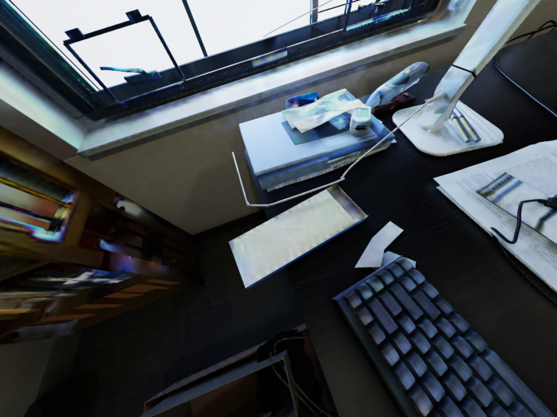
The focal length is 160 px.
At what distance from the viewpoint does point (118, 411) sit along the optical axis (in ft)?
2.482

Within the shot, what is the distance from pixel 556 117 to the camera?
1.149ft

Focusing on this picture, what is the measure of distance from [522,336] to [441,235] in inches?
5.34

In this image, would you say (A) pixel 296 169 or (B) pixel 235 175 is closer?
(A) pixel 296 169

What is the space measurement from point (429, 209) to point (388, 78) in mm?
592

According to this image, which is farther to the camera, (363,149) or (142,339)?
(142,339)

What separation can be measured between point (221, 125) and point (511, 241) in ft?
2.303

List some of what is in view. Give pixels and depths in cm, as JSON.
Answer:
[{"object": "white desk lamp", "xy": [474, 60], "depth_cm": 26.1}, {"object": "white flat box", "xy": [254, 264], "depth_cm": 27.1}, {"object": "keyboard", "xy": [470, 383], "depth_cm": 16.3}]

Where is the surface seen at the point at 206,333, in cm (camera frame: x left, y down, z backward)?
(38.4, 66.9, -86.1)

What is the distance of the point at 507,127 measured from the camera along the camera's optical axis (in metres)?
0.359

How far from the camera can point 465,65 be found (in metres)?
0.270

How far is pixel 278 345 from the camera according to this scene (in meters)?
0.619

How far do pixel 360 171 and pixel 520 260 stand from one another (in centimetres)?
26.0

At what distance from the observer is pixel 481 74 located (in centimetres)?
46.5

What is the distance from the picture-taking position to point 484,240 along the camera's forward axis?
25.6 cm

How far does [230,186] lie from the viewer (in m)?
0.799

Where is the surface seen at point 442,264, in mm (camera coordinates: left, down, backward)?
(-252, 87, -248)

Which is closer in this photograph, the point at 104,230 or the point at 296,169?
the point at 296,169
